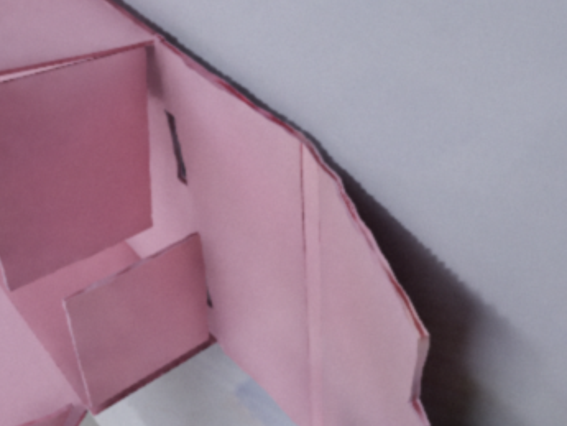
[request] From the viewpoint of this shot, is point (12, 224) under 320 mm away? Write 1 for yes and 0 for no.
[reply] 1
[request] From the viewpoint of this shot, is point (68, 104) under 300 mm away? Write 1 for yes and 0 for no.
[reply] 1
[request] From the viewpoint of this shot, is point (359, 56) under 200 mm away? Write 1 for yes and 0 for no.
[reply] 1
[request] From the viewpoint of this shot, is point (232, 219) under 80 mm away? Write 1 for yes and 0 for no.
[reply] 0
